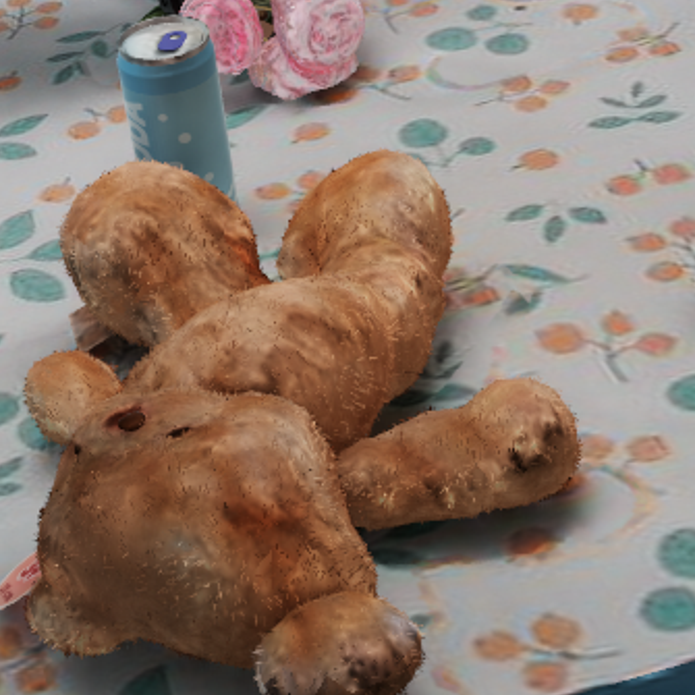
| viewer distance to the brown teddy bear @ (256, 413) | 0.99 metres |
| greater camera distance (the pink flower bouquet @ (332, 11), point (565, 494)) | The pink flower bouquet @ (332, 11) |
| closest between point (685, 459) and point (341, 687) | Point (341, 687) |
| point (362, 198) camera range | 1.16 metres |
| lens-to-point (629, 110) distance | 1.38 metres |
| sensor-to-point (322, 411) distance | 1.04 metres |
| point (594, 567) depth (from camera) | 1.04 metres |
